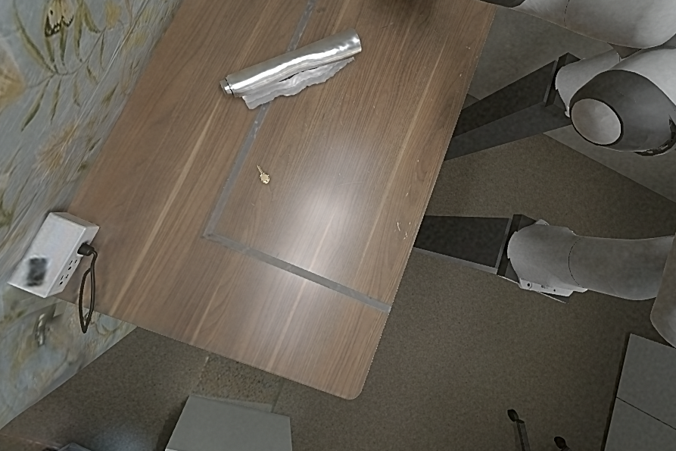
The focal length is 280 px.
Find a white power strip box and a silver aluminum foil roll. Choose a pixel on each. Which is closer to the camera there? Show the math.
White power strip box: at (50, 277), depth ≈ 51.6 cm
Silver aluminum foil roll: at (338, 49), depth ≈ 65.7 cm
Compare the depths: 51.6 < 65.7
Answer: white power strip box
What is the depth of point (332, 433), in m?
1.459
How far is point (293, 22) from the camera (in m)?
0.693
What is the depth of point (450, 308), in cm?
163.7
